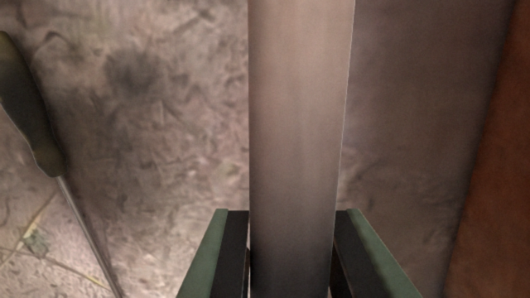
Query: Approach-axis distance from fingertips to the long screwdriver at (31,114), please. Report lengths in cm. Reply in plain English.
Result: In the gripper's forward direction, the gap from the tips to the long screwdriver at (31,114) measures 14.8 cm.
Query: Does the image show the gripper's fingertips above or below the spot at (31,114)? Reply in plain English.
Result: The gripper's fingertips appear below the spot at (31,114) in the image.
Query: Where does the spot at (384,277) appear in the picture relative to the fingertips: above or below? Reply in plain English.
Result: In the picture, the spot at (384,277) is below the fingertips.
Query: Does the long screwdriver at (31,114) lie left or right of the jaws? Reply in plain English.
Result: Aligning the TCP with the long screwdriver at (31,114) requires a shift to the left.
